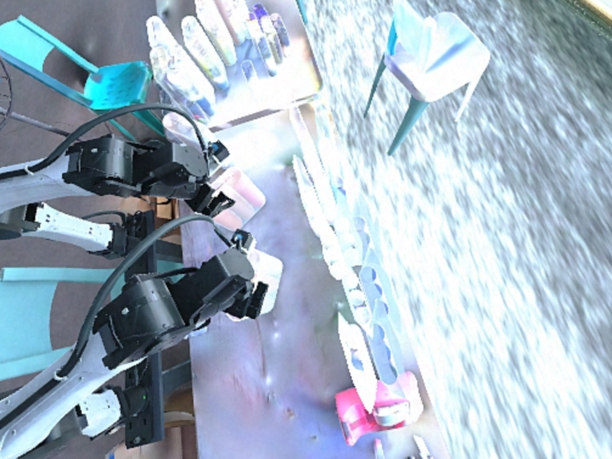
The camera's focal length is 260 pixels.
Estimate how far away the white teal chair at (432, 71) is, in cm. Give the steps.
Physical size ~ 48.4 cm
Endpoints: (379, 61), (477, 81)
Size in pixels = sqrt((477 - 379)**2 + (81 - 61)**2) = 100 px
Distance = focal length * physical size / size in pixels = 260 * 48.4 / 100 = 125.8 cm
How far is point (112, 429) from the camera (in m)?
0.543
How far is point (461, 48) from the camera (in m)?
1.180
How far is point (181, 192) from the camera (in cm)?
50.0
